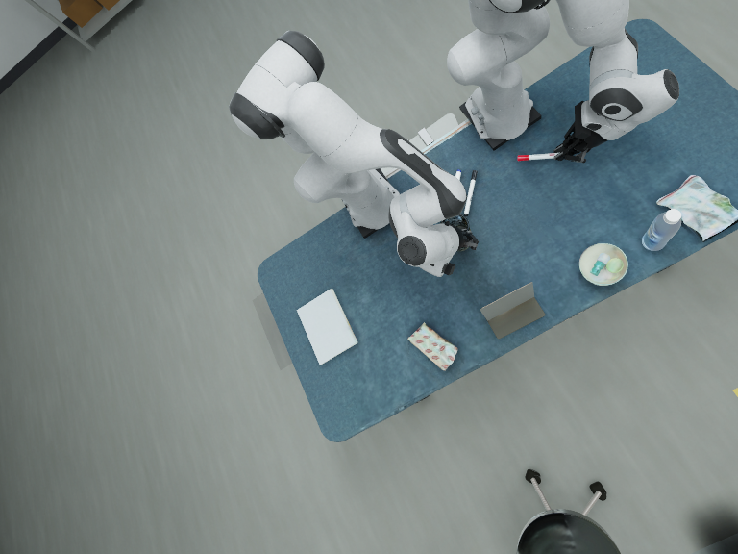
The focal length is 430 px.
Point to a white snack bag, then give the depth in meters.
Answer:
(705, 203), 1.102 meters

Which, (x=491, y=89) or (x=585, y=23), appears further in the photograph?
(x=491, y=89)

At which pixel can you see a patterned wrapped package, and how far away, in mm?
(427, 344), 1268 mm

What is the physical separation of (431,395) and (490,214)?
0.993 meters

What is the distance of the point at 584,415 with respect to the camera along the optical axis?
5.746 ft

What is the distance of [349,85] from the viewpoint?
8.543 ft

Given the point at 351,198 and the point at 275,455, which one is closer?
the point at 351,198

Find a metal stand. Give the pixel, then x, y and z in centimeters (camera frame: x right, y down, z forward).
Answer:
[505, 318], at (39.2, 11.9, 123.5)

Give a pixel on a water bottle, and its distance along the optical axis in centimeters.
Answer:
(656, 237), 105.6 centimeters

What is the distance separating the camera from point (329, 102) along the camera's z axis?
78.5 cm

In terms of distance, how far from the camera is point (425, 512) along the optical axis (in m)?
1.876

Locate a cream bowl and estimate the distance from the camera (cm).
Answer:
[589,264], 118.9 cm

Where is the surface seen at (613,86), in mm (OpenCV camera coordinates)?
(535, -417, 943)

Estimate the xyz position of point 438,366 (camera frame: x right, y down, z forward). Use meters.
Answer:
(0.200, 0.258, 1.241)

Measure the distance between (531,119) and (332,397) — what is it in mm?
1068

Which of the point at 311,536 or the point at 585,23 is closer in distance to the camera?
the point at 585,23

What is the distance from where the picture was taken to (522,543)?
4.319 feet

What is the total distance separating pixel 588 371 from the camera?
1.784 meters

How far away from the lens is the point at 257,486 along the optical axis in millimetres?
2186

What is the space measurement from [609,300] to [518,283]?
82.0 centimetres

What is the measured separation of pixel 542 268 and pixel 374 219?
53.1cm

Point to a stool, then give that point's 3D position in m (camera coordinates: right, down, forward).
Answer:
(552, 529), at (0.550, 0.758, 1.297)

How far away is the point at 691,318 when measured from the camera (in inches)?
66.97
